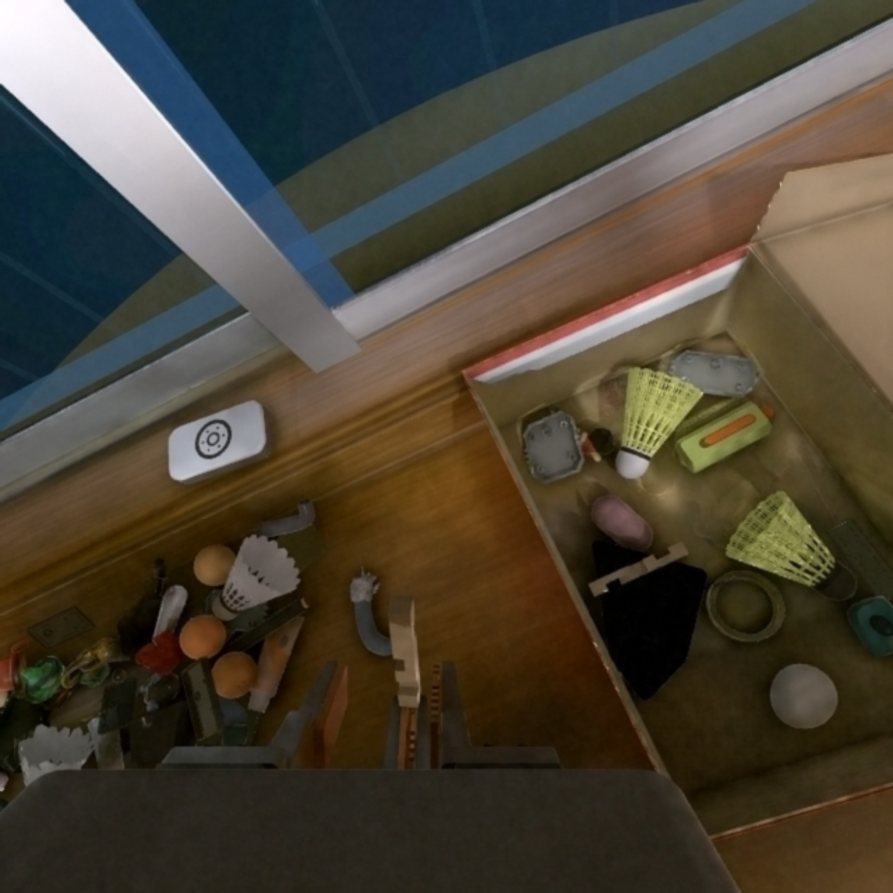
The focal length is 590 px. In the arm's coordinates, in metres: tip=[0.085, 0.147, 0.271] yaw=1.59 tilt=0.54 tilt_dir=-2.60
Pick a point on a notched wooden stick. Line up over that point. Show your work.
Notched wooden stick: at (408, 673)
Spot straight below the gripper: (531, 674)
Error right in the image ≈ -0.017 m
Error up in the image ≈ 0.003 m
Image right, in the arm's axes = (cos(yaw), sin(yaw)) = (cos(1.59), sin(1.59)) = (-0.019, 1.000)
Image up, in the arm's axes = (-sin(yaw), cos(yaw)) = (-1.000, -0.019)
Move = error right × image right + error up × image up = -0.017 × (-0.019, 1.000) + 0.003 × (-1.000, -0.019) = (-0.003, -0.017) m
New position = tip + move = (0.085, 0.147) + (-0.003, -0.017) = (0.082, 0.130) m
Distance to move = √((-0.003)² + (-0.017)²) = 0.017 m
Lined up before the move (within 0.02 m)? 0.017 < 0.02, so yes
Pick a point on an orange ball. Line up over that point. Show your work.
Orange ball: at (208, 635)
Spot straight below the gripper: (531, 674)
Error right in the image ≈ -0.277 m
Error up in the image ≈ 0.033 m
Image right, in the arm's axes = (cos(yaw), sin(yaw)) = (cos(1.59), sin(1.59)) = (-0.019, 1.000)
Image up, in the arm's axes = (-sin(yaw), cos(yaw)) = (-1.000, -0.019)
Move = error right × image right + error up × image up = -0.277 × (-0.019, 1.000) + 0.033 × (-1.000, -0.019) = (-0.028, -0.278) m
New position = tip + move = (0.085, 0.147) + (-0.028, -0.278) = (0.057, -0.131) m
Distance to move = √((-0.028)² + (-0.278)²) = 0.279 m
Lined up before the move (within 0.02 m)? 0.279 ≥ 0.02, so no
